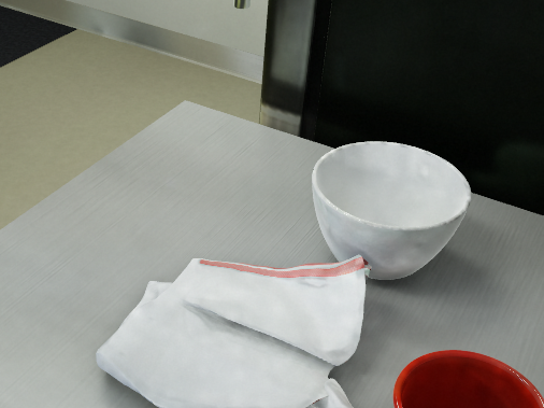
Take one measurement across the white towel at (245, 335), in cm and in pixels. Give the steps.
Real size ≈ 17.2 cm
Edge pixels: (120, 326), (357, 343)
Apparent size = sqrt((357 - 120)^2 + (343 - 326)^2) = 238 px
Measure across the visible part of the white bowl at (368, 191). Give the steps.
Real size ≈ 12.6 cm
Edge pixels: (313, 168), (448, 241)
Apparent size = sqrt((448 - 313)^2 + (241 - 168)^2) = 153 px
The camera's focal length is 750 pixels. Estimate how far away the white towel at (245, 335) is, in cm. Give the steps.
Distance from the camera = focal length * real size / apparent size = 750 * 17.2 / 238 = 54.2 cm
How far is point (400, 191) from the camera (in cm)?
68.4
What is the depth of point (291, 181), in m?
0.756
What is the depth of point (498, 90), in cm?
75.7
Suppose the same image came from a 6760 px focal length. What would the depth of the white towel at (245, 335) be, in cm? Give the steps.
Distance from the camera = focal length * real size / apparent size = 6760 * 17.2 / 238 = 488.5 cm
